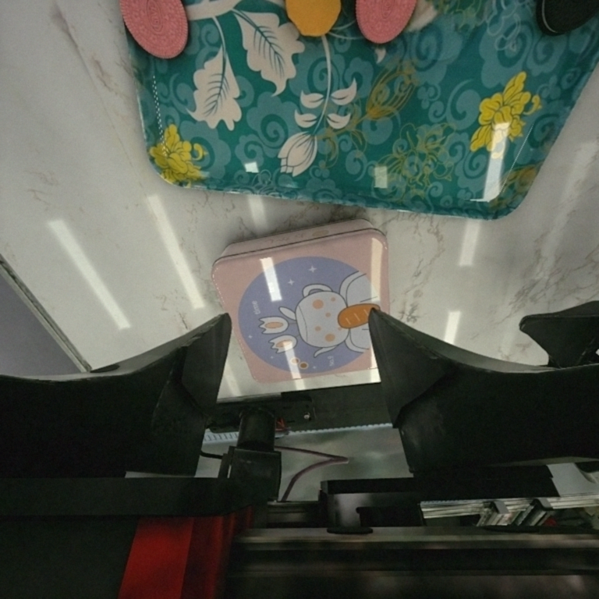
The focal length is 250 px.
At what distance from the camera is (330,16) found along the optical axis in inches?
7.48

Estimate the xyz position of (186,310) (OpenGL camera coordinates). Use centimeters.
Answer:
(-15.8, -1.6, -34.7)

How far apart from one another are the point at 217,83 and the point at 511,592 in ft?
1.005

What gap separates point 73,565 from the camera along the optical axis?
0.023 meters

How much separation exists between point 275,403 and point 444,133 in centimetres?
43.1

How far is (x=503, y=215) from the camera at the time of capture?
0.876ft

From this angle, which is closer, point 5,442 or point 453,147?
point 5,442

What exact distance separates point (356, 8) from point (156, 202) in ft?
0.803

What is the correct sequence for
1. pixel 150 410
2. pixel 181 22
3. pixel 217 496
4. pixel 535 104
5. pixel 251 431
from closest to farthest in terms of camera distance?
1. pixel 217 496
2. pixel 150 410
3. pixel 181 22
4. pixel 535 104
5. pixel 251 431

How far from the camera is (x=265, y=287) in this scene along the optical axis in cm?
25.9

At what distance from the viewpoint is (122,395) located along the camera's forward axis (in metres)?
0.064

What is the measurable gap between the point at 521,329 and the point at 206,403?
0.260 metres

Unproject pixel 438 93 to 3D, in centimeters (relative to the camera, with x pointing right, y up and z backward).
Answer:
(12.5, 18.5, -22.3)

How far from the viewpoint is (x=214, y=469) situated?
0.567 metres

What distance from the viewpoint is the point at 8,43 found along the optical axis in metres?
0.207

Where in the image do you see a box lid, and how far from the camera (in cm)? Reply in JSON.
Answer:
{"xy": [273, 320], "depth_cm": 28.1}

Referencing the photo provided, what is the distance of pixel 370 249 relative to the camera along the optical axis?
0.784 ft

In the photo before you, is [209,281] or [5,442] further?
[209,281]
